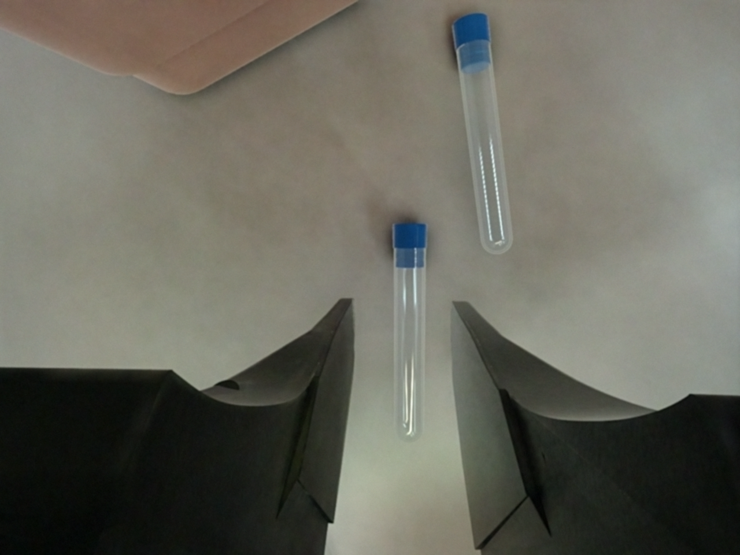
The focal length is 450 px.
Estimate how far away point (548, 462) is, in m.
0.062
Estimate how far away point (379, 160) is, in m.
0.178
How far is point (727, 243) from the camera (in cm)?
17.0
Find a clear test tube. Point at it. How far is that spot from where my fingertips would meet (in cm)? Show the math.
Where the fingertips would meet: at (402, 297), depth ~ 14.2 cm
Clear test tube: at (408, 304), depth ~ 16.9 cm
Forward = object depth - fingertip depth = 16.9 - 14.2 = 2.7 cm
Right of the fingertips ~ 0.4 cm
Down from the fingertips ~ 0.4 cm
Total distance = sqrt(forward**2 + right**2 + down**2) = sqrt(2.7**2 + 0.4**2 + 0.4**2) = 2.8 cm
